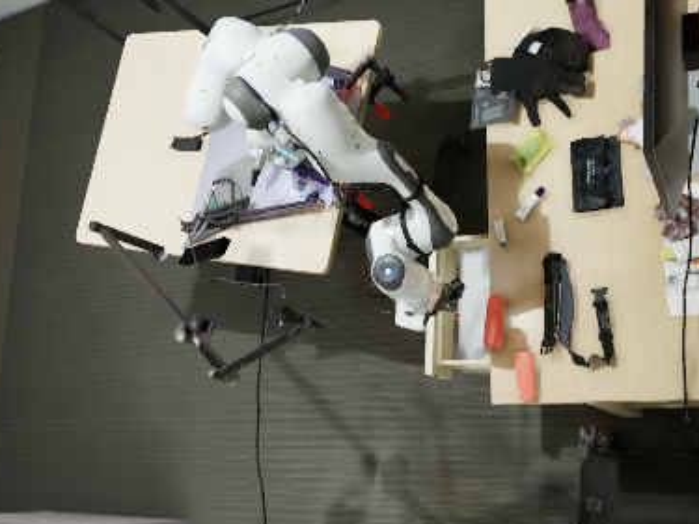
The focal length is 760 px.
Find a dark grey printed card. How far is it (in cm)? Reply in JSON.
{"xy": [493, 109], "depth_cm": 182.9}
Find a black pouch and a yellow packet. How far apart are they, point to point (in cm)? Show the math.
Black pouch: at (588, 172), depth ≈ 167.5 cm
Yellow packet: at (537, 144), depth ≈ 174.4 cm
Difference across the image ≈ 12.1 cm
Depth difference = 174.4 - 167.5 = 6.9 cm
Straight-line distance = √(difference across the image² + depth difference²) = √(12.1² + 6.9²) = 13.9 cm
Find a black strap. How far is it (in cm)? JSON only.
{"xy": [561, 327], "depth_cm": 163.7}
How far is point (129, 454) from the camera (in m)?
3.17
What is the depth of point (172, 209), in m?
2.18
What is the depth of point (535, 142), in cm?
174.5
